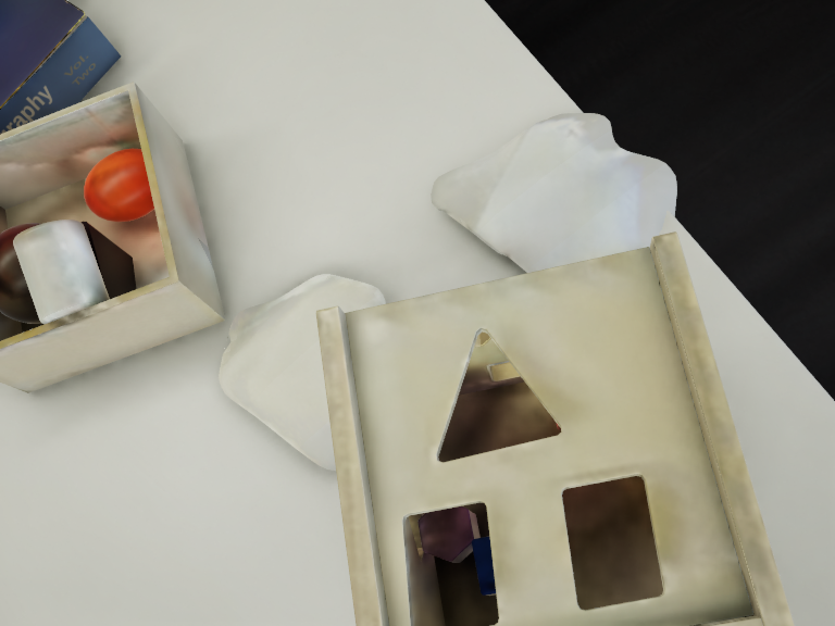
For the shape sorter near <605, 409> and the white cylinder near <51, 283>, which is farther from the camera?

white cylinder

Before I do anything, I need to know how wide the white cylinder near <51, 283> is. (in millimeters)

34

